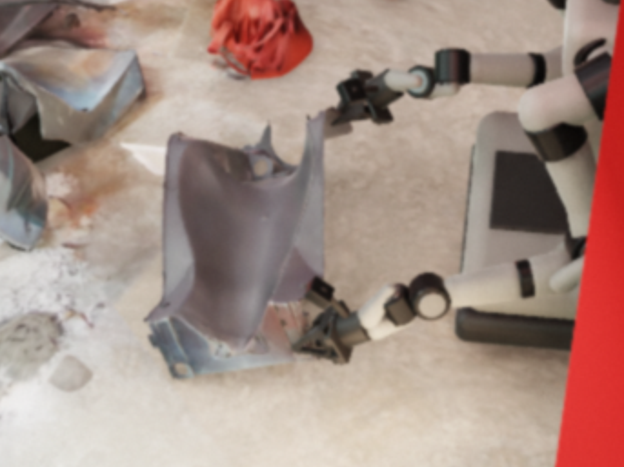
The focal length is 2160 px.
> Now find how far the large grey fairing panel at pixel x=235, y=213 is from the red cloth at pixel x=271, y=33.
about 0.54 metres
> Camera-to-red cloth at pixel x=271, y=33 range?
about 4.28 metres
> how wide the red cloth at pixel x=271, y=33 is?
about 0.21 metres
